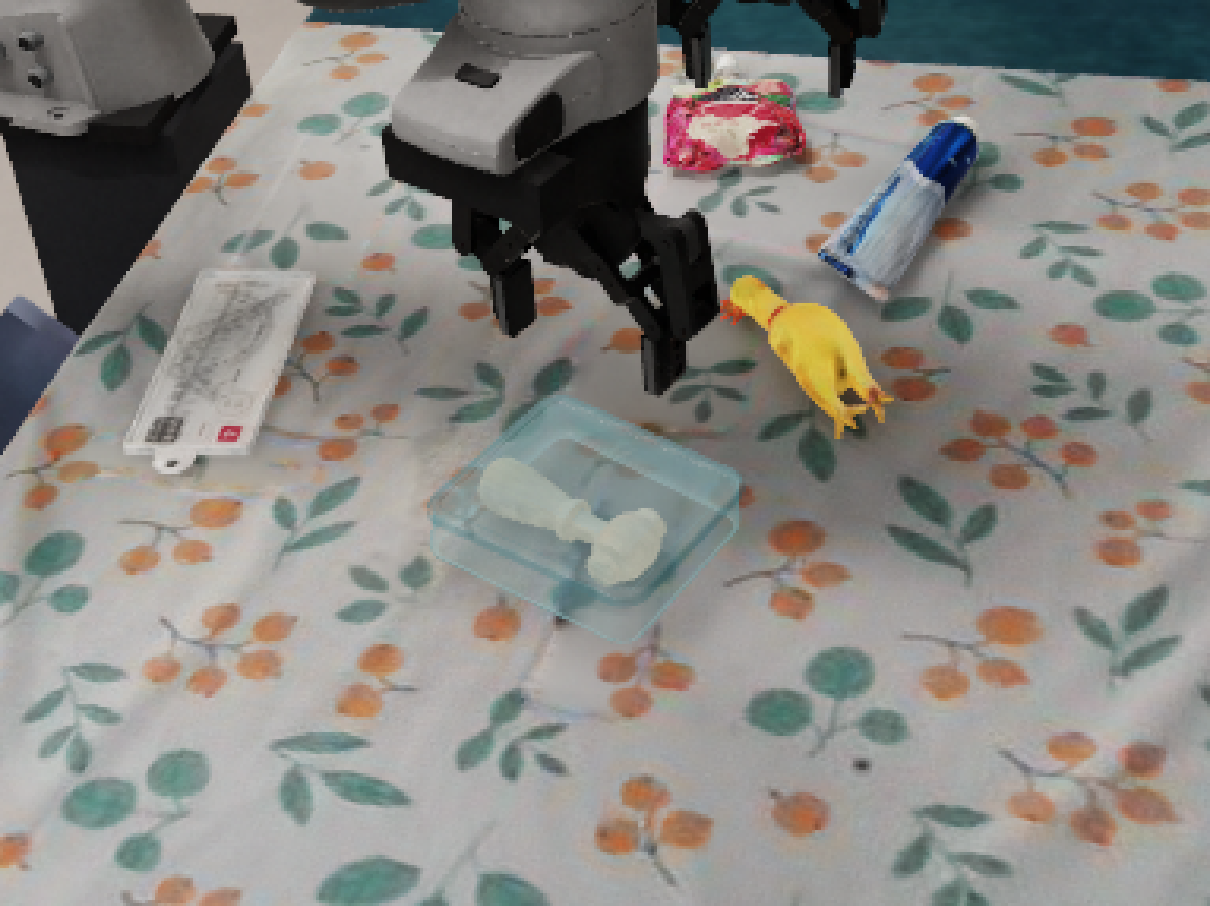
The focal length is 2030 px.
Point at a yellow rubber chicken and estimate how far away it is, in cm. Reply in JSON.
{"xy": [800, 329], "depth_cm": 117.5}
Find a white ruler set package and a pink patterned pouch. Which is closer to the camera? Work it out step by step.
White ruler set package: at (229, 355), depth: about 124.4 cm
Pink patterned pouch: at (731, 115), depth: about 139.3 cm
Depths: 124.4 < 139.3
Closer: white ruler set package
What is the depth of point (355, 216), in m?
1.371
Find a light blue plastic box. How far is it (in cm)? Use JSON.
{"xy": [560, 601], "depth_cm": 104.3}
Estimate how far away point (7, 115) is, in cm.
148.9
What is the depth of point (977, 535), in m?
1.079
